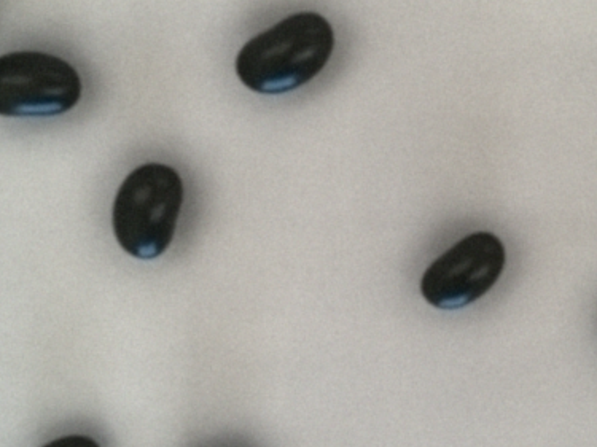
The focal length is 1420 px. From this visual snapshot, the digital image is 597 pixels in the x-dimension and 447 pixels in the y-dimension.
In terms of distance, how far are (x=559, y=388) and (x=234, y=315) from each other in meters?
0.034

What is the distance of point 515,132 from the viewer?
137 millimetres

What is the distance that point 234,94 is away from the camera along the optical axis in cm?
13.8

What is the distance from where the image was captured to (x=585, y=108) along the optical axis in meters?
0.136

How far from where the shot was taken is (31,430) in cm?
14.9

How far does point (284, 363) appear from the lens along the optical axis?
145mm

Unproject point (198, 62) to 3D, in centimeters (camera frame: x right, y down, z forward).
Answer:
(-1.0, -1.5, 13.7)

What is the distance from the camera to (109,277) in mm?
144

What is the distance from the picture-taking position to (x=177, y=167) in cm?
14.0

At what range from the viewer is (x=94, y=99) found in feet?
0.455

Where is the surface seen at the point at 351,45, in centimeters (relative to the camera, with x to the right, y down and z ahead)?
(0.5, -1.7, 13.6)

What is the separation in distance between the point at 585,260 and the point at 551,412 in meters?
0.017

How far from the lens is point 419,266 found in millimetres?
142

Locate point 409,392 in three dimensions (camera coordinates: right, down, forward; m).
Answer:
(0.011, 0.017, 0.145)
